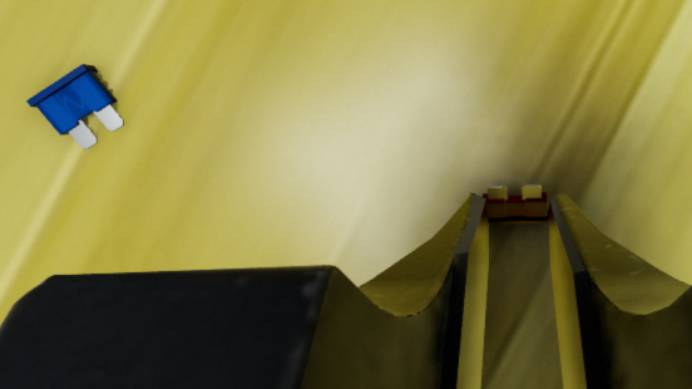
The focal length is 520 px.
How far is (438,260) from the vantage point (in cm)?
9.5

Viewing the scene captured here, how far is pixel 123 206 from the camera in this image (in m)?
0.186

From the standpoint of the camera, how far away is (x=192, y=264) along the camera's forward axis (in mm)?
181

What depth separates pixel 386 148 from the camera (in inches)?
6.46

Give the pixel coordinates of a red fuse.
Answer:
[497, 197]

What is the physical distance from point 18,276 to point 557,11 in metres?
0.181

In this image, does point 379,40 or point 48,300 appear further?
point 379,40

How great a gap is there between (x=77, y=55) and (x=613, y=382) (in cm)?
17.9

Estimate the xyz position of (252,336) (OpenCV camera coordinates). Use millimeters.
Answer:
(-5, 8, 35)

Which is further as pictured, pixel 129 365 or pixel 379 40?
pixel 379 40

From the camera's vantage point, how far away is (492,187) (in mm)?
131

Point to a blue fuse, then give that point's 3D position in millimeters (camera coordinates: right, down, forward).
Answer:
(78, 98), at (-71, -29, 185)

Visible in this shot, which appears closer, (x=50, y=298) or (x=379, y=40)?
(x=50, y=298)

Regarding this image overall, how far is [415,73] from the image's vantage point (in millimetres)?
161

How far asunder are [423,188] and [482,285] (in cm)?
4.6

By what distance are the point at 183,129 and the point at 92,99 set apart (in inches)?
1.02

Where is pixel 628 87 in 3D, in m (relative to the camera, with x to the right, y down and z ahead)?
(0.089, -0.034, 0.143)

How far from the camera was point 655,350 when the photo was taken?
43mm

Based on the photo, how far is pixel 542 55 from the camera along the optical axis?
0.491 ft
